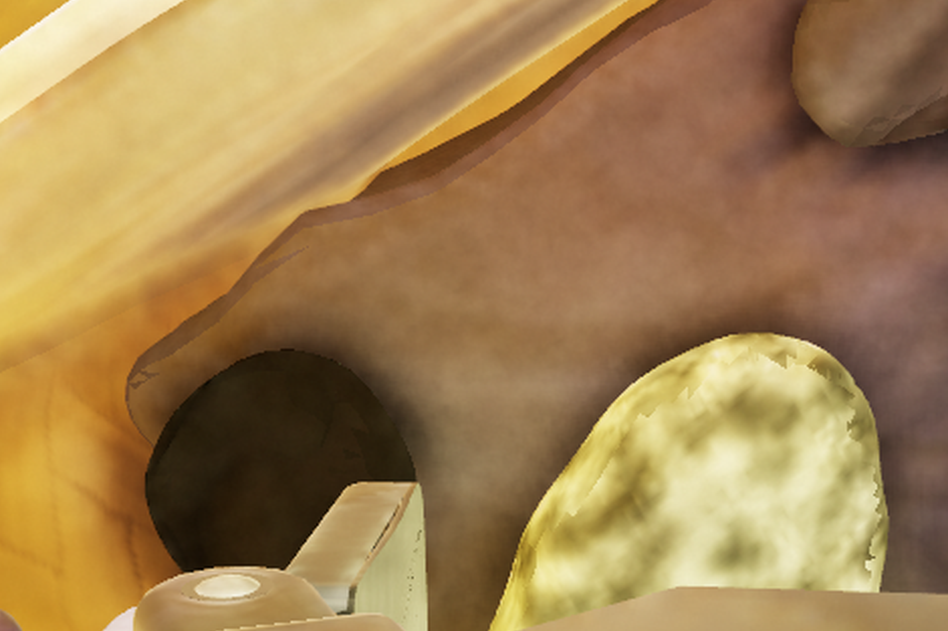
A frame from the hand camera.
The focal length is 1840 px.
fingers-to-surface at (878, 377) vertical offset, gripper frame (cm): up: 0.7
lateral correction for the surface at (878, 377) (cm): right: 2.1
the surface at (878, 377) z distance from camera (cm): 24.0
